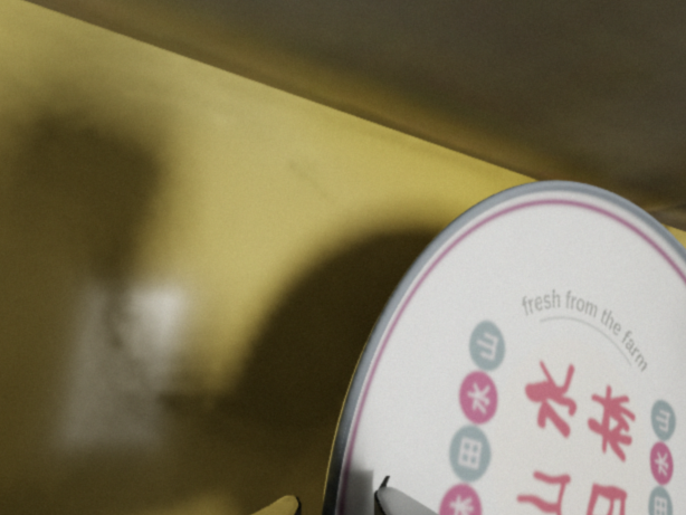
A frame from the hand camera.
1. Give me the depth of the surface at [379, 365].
9.4cm.
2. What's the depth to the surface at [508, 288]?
12.9cm.
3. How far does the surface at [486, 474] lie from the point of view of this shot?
11.5cm.
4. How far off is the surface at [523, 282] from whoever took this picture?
13.2cm.
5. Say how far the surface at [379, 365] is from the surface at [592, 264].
9.3cm.
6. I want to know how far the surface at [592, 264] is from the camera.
14.5cm.
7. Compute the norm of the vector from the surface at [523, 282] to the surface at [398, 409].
5.8cm.
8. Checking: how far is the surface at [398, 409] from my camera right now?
10.1cm.
